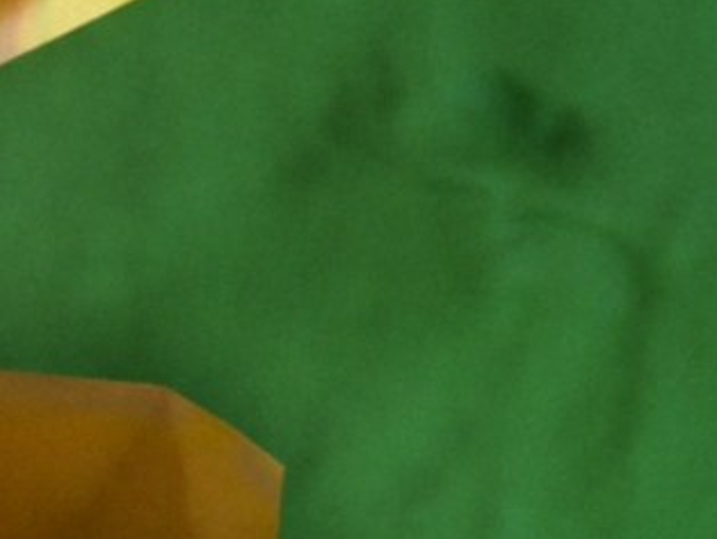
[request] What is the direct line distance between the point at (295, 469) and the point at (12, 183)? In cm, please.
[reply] 5.2
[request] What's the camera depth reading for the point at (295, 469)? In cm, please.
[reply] 16.7
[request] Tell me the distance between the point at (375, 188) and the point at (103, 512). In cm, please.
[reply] 5.2
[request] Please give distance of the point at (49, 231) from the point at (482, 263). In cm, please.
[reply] 5.4
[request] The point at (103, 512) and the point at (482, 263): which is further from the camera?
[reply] point at (482, 263)
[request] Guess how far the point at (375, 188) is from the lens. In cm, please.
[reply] 15.4
